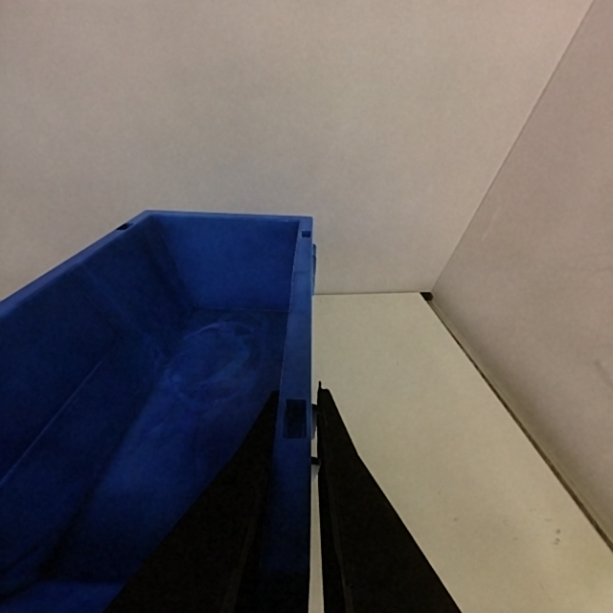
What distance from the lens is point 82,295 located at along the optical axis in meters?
0.130

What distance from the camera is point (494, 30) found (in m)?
0.259

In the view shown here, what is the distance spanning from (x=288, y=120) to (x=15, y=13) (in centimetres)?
29.3

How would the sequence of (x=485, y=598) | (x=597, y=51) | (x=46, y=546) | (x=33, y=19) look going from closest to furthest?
(x=46, y=546), (x=485, y=598), (x=33, y=19), (x=597, y=51)

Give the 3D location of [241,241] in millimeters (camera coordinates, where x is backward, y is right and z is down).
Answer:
(-199, -60, -60)

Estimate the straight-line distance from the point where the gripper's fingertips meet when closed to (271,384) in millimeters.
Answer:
101

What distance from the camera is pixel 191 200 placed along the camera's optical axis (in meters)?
0.355

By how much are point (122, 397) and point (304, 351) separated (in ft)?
0.526

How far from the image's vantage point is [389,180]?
36.1cm

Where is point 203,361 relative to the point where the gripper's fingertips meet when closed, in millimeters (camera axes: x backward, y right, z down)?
(-107, -97, 8)

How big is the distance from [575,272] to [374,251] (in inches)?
10.96

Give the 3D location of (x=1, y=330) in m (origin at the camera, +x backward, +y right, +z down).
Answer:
(-0.096, -0.137, 0.011)

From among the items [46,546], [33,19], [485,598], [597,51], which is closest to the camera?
[46,546]

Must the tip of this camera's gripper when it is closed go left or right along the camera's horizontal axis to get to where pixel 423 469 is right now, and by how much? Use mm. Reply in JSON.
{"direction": "right", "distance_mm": 150}

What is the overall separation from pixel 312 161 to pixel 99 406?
0.380 m

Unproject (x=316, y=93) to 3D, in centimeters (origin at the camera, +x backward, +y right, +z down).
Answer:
(-28.2, 1.3, -28.2)

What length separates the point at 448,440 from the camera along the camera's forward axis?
0.961 ft

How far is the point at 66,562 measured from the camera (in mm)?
115

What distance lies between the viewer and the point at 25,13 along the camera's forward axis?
0.223 metres

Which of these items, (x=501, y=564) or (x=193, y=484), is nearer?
(x=193, y=484)

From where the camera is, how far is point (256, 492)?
5.0 centimetres

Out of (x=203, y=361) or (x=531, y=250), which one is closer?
(x=203, y=361)

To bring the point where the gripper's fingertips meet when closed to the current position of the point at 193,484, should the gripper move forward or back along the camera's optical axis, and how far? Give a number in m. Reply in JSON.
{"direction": "forward", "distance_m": 0.042}

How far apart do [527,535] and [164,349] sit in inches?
16.75

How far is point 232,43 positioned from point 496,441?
1.986ft

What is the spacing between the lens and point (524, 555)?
218mm

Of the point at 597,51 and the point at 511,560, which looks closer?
the point at 511,560
